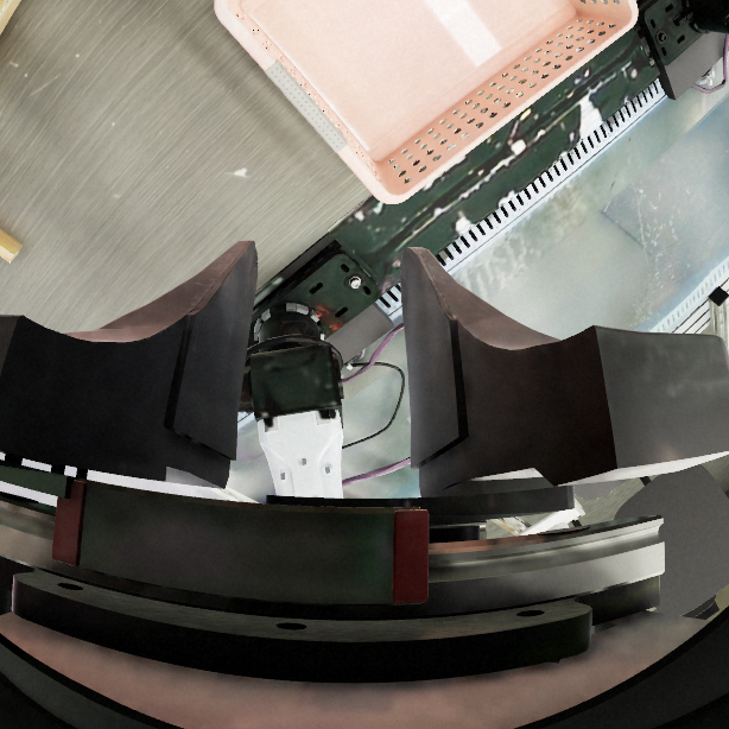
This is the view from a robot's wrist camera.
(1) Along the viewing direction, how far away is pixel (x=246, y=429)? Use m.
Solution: 0.587
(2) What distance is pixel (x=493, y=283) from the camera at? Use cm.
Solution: 51.2
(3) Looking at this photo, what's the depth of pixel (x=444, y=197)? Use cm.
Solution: 42.8
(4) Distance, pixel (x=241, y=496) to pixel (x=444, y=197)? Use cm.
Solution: 53.5
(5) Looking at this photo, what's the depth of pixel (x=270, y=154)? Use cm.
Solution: 36.9
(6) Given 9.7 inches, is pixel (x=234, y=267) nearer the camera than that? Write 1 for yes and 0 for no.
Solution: 1
